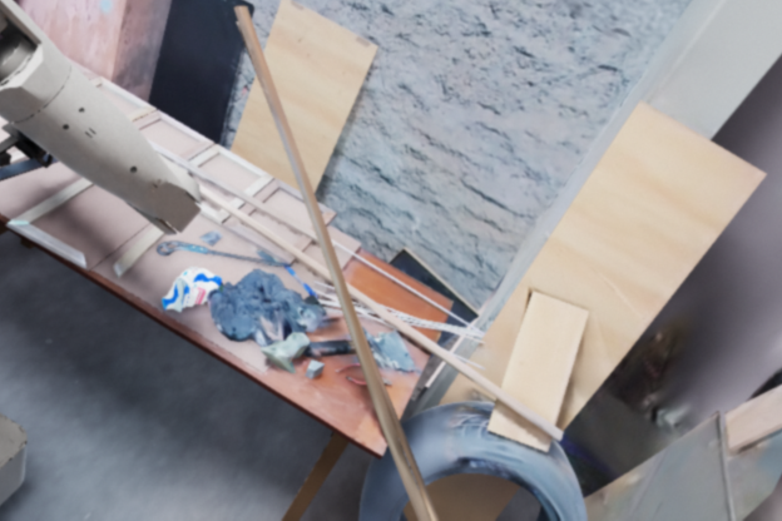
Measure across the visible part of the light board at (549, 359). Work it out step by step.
Actual size: about 15.9 cm
Opposite edges: (514, 348), (572, 367)
Size in the image = sqrt((572 - 514)^2 + (367 - 348)^2) = 61 px
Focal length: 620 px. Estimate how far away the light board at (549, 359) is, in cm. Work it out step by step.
Depth = focal length * actual size / size in the image = 620 * 15.9 / 61 = 161.6 cm
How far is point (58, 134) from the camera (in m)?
0.83
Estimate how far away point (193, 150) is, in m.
1.81
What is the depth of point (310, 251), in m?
1.71
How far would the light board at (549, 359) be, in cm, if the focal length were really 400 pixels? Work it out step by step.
Depth = focal length * actual size / size in the image = 400 * 15.9 / 61 = 104.3 cm
